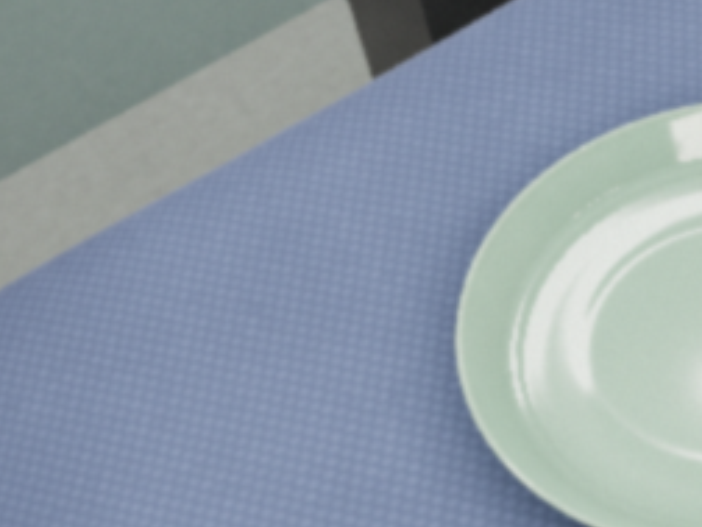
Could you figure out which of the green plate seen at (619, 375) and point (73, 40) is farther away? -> point (73, 40)
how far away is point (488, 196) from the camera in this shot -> around 81.6cm
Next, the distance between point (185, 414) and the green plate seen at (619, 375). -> around 16.5cm
